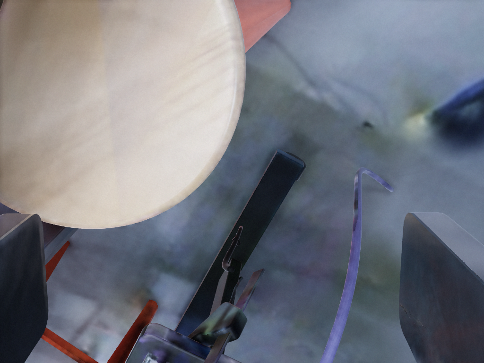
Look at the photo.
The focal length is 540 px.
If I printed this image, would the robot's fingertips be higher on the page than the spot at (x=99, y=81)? no
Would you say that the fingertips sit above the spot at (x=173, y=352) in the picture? yes
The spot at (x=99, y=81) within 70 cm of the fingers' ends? yes
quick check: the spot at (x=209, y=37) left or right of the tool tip left
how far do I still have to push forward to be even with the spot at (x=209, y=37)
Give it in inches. 15.4 in
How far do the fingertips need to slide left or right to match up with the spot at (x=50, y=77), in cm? left 17.4 cm
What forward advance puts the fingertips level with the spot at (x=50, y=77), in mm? 412 mm
